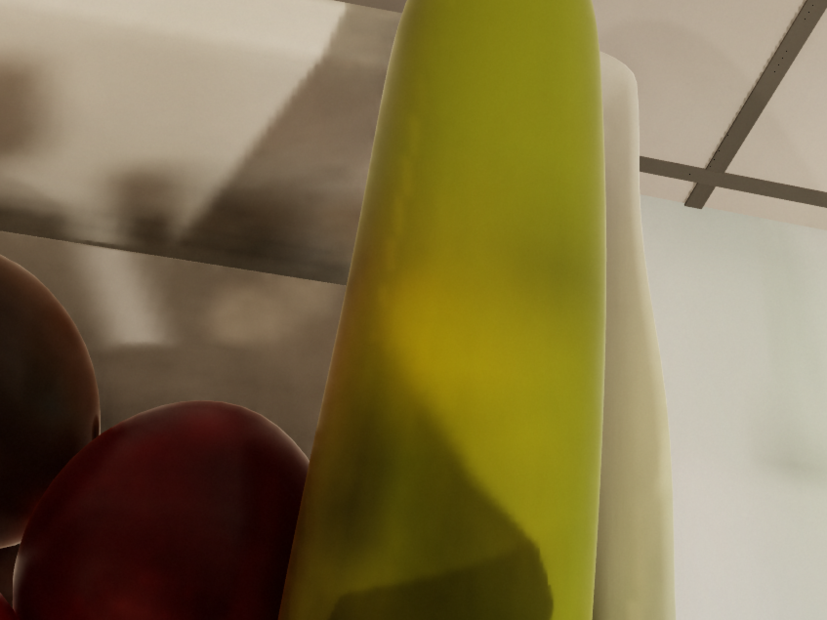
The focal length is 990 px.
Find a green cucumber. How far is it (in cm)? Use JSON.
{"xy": [422, 507], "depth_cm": 19.0}
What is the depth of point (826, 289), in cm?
43.1
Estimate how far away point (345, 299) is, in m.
0.235
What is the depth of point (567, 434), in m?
0.204
